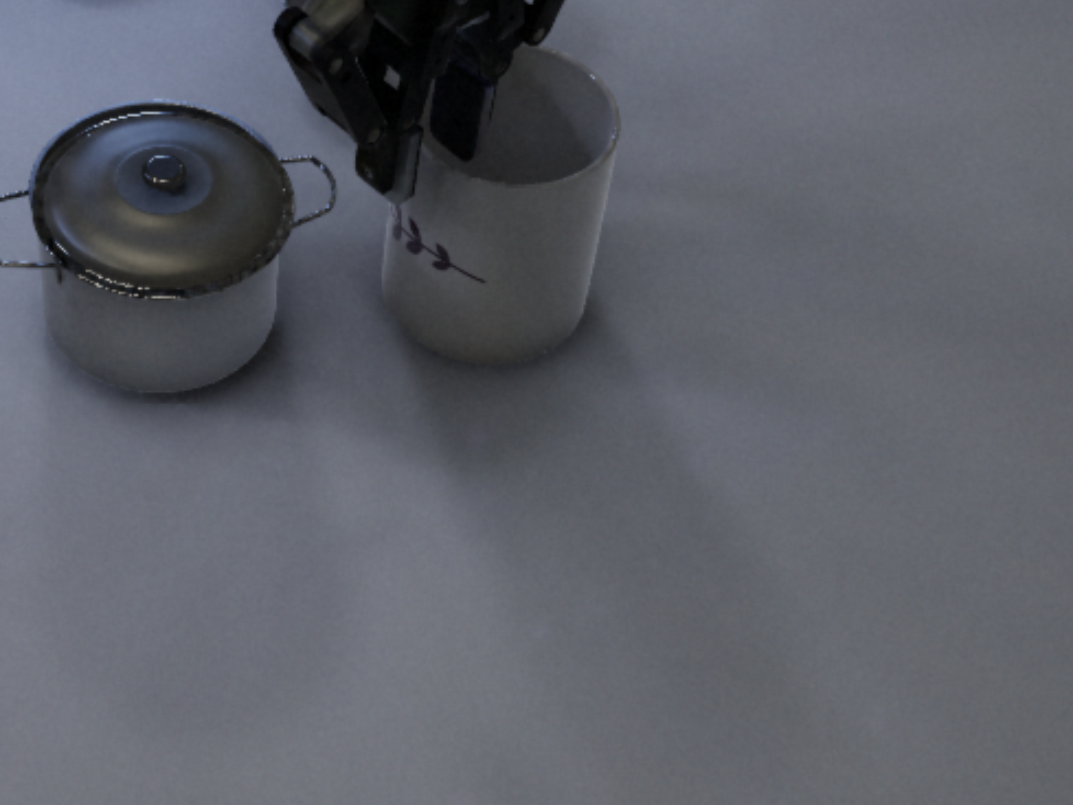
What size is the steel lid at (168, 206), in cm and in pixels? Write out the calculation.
Physical size ≈ 9.6 cm
Edges: (31, 206), (295, 206)
Size in pixels = 295 − 31 = 264 px
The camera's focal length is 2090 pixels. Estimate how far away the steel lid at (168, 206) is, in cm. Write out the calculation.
Distance = focal length × physical size ÷ size in pixels = 2090 × 9.6 ÷ 264 = 76.0 cm
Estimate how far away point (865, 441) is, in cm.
79.8
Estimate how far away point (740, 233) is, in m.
0.869
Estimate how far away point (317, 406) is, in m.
0.791
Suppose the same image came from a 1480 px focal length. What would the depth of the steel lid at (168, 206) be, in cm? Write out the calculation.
Distance = focal length × physical size ÷ size in pixels = 1480 × 9.6 ÷ 264 = 53.8 cm
